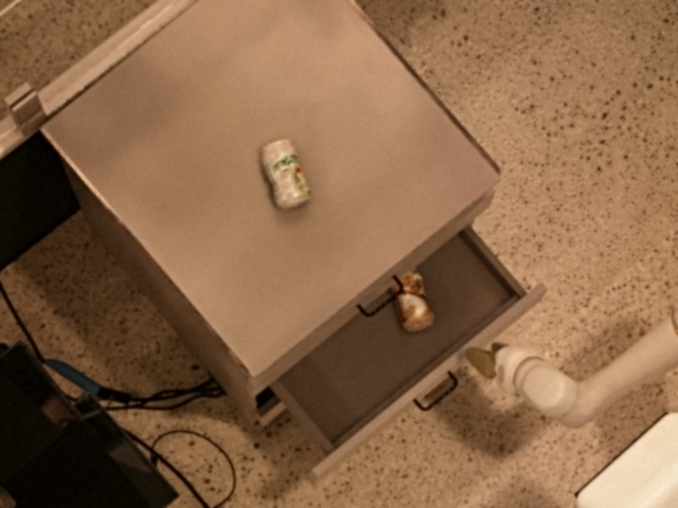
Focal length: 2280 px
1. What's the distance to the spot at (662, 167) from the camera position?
It's roughly 4.95m from the lens.
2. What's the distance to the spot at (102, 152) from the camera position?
It's roughly 4.10m from the lens.
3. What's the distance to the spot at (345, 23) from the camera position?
It's roughly 4.16m from the lens.
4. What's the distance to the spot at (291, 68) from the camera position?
It's roughly 4.14m from the lens.
